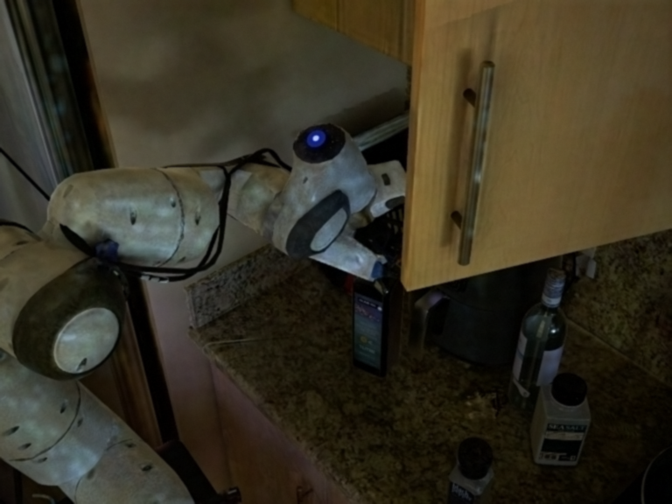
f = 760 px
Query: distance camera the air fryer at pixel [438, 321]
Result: 145.2 centimetres
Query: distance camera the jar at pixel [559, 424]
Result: 122.7 centimetres
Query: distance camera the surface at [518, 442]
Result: 133.7 centimetres
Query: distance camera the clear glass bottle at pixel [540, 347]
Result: 127.5 centimetres
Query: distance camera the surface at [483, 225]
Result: 75.4 centimetres
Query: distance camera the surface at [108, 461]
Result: 92.2 centimetres
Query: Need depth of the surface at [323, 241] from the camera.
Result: 102.7 centimetres
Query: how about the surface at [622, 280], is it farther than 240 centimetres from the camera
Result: no
